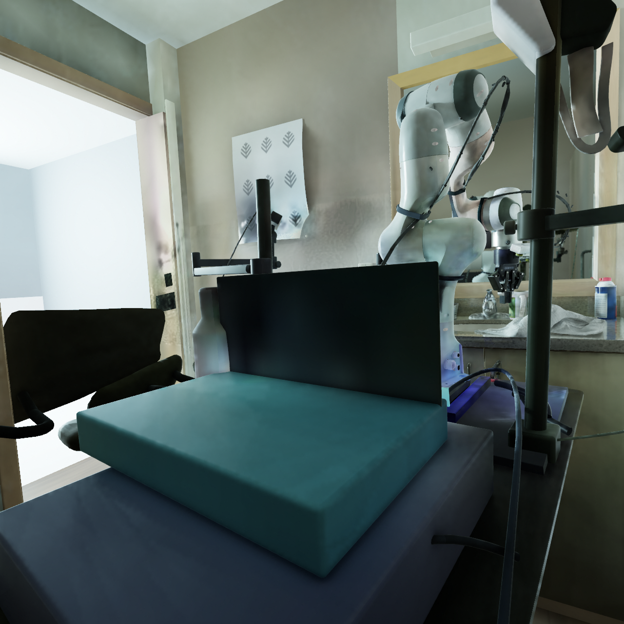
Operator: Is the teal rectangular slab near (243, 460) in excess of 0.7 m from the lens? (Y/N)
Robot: N.
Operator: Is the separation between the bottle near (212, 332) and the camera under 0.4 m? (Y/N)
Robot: N.
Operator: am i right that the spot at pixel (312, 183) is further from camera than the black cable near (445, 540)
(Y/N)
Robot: Y.
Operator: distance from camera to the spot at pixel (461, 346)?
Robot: Approx. 0.930 m.
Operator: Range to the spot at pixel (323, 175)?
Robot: Approx. 1.927 m.
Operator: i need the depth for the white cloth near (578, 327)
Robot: Approx. 1.118 m.
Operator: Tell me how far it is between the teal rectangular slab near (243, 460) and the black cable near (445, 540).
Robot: Approx. 0.198 m.
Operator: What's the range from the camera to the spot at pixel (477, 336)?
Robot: Approx. 1.141 m.
